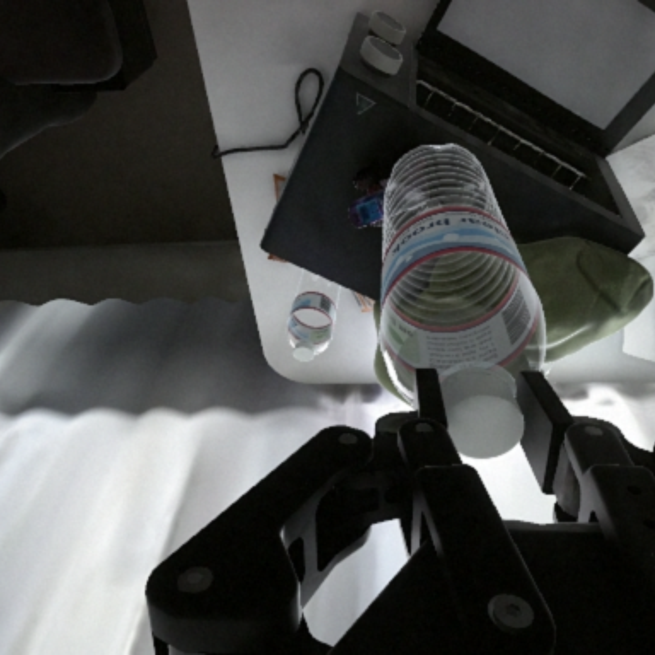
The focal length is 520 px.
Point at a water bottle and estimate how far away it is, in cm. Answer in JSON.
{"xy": [435, 306], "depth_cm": 17.6}
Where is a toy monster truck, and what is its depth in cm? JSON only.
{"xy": [370, 217], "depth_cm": 50.0}
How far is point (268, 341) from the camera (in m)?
0.91
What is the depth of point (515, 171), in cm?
50.5
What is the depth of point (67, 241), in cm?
165.6
